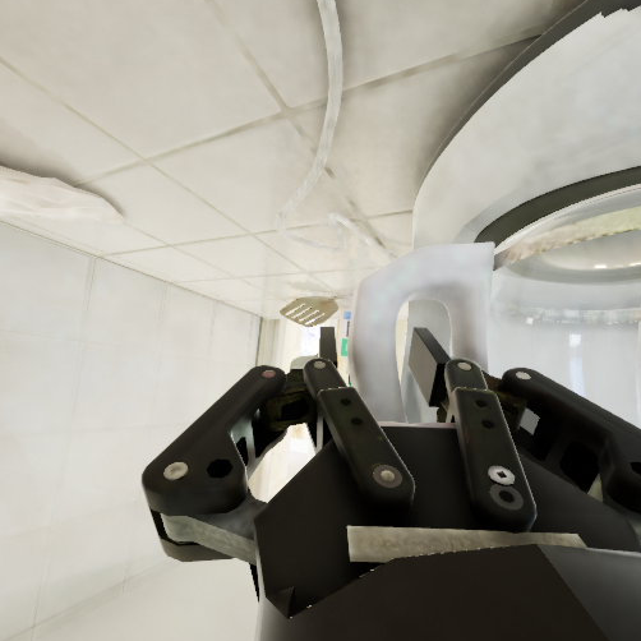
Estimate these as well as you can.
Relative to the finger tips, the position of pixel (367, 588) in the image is lower.
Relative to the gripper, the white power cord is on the left.
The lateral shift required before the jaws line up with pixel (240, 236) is 0.10 m to the left.
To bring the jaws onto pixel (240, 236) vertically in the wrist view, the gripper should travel 0.02 m up.
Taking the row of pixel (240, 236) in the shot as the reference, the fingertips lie below it.
